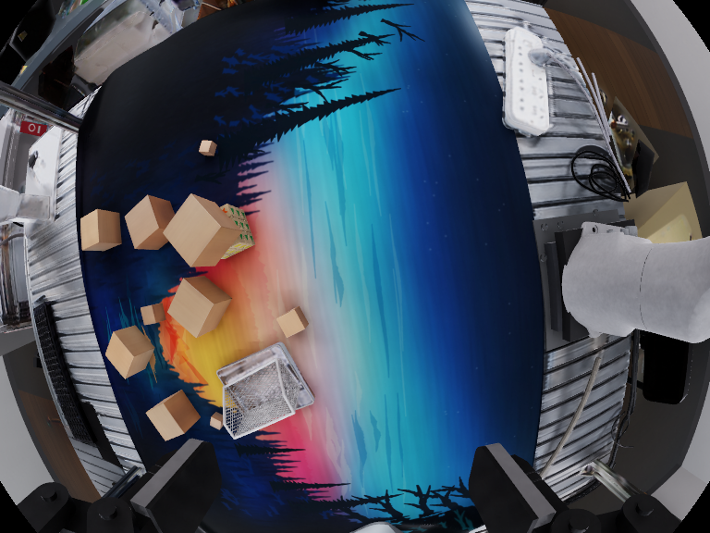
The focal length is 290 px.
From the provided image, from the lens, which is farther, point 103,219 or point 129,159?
point 129,159

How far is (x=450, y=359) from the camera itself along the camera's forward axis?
393mm

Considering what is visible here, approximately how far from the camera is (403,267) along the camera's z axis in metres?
0.392

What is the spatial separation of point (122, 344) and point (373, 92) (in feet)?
1.871

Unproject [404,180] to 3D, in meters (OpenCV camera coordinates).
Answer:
(0.070, -0.121, 0.389)

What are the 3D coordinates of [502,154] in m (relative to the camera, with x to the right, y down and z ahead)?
(0.231, -0.176, 0.384)

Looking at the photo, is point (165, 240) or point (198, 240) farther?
point (165, 240)

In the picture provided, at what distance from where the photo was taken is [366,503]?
40.3 cm

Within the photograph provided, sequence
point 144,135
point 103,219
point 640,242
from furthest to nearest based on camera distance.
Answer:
point 144,135 > point 103,219 > point 640,242

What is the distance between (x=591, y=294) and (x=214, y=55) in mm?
732

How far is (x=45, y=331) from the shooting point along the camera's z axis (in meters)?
0.395

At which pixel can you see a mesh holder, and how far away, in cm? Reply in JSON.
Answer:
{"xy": [287, 399], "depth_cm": 32.1}

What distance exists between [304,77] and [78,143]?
0.539m

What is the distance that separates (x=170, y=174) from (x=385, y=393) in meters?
0.497

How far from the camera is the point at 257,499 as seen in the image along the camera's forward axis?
0.408 meters

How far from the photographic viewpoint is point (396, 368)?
0.395 meters

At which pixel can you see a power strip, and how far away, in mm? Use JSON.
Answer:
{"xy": [527, 91], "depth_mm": 354}

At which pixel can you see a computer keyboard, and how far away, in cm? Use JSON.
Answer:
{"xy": [76, 410], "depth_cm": 40.1}

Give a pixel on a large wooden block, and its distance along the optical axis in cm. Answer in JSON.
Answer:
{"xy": [143, 231], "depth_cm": 34.0}

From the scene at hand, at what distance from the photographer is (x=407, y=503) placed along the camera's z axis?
1.317 feet

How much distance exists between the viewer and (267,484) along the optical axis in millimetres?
406
